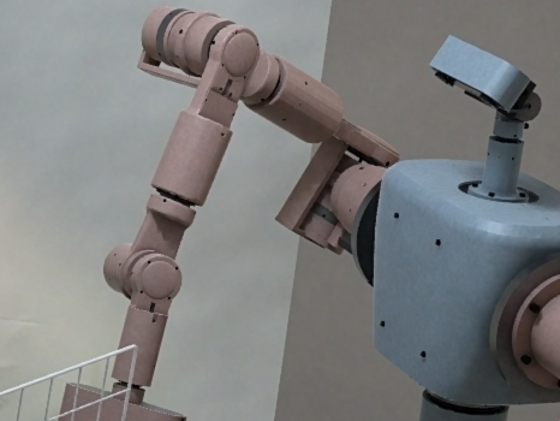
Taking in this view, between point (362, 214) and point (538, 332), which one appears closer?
point (538, 332)

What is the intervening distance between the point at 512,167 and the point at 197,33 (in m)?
0.40

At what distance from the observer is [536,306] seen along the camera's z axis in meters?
2.44

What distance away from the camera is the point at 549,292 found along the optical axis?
2444 millimetres

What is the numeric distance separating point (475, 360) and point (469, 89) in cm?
29.7

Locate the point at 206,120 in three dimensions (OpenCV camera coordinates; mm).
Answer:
(-84, -102, 2642)

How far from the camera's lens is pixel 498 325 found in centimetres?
244.1

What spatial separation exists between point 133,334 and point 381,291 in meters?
0.29

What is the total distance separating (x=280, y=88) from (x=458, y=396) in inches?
18.52

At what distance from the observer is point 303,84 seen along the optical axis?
2.81m

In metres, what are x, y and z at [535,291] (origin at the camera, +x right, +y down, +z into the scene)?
(0.269, 0.085, 2.443)

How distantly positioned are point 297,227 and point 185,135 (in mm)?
329

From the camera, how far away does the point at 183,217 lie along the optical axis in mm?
2645

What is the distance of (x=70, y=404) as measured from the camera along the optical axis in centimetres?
263.2

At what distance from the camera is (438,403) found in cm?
270.8

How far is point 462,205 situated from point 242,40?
0.33 m

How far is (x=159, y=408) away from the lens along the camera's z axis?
262.2cm

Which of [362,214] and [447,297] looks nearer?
[447,297]

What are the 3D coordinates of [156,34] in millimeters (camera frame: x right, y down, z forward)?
(-145, -207, 2721)

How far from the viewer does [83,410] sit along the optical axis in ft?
8.61
